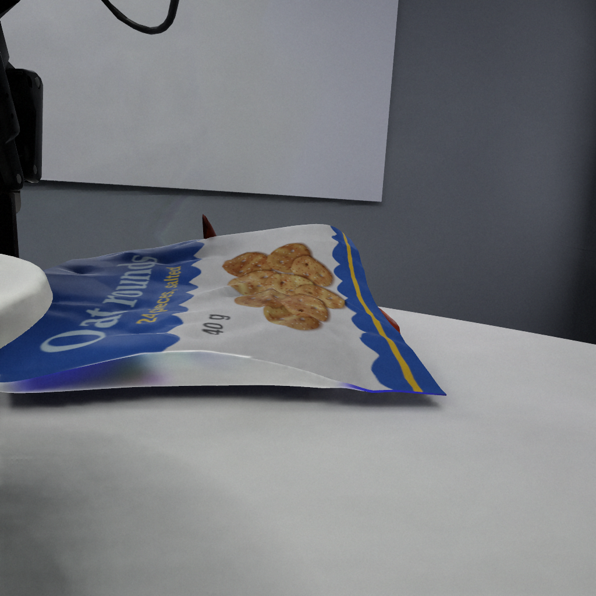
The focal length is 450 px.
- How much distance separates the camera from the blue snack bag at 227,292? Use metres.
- Approx. 0.210 m
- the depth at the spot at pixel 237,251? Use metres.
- Approx. 0.246 m
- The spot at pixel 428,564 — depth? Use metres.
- Approx. 0.092 m
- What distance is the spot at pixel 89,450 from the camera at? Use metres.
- Approx. 0.131 m
